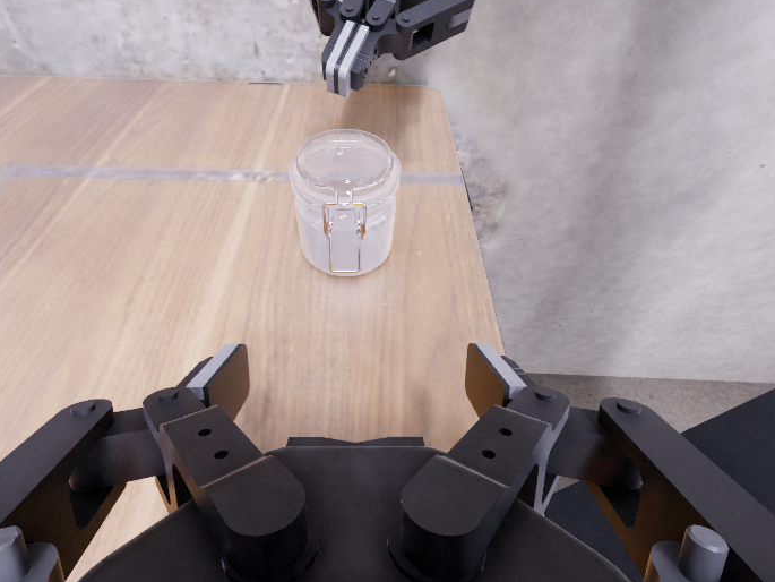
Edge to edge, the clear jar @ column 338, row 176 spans 3.0 in.
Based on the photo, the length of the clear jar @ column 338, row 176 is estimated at 4.3 in.
